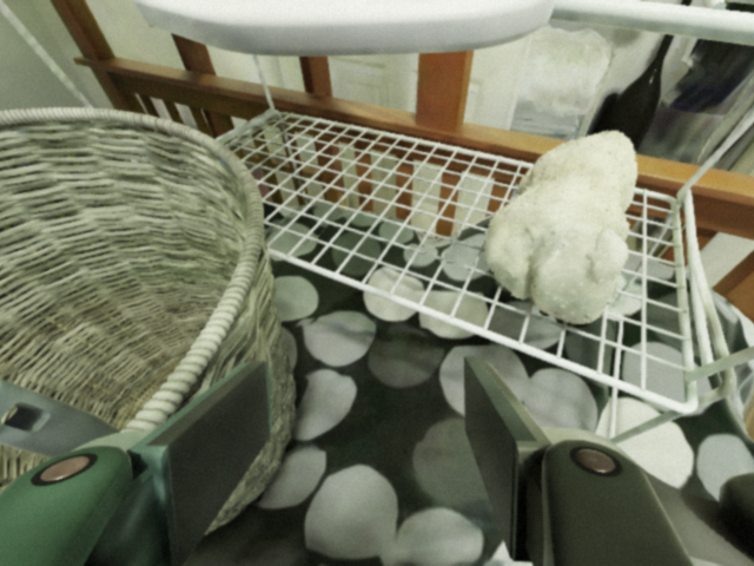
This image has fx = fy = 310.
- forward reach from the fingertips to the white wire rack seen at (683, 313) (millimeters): 157
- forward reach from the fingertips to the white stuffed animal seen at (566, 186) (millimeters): 146
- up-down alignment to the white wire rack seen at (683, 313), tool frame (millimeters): down: 13
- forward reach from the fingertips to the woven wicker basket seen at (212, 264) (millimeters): 201
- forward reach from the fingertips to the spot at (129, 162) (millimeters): 151
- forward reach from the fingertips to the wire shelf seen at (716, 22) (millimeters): 7
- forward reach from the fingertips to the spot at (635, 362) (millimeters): 301
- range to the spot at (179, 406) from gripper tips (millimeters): 68
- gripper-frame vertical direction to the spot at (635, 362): down
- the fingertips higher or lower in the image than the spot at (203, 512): higher
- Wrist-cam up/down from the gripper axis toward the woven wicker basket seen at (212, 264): up
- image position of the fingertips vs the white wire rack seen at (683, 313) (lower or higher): lower
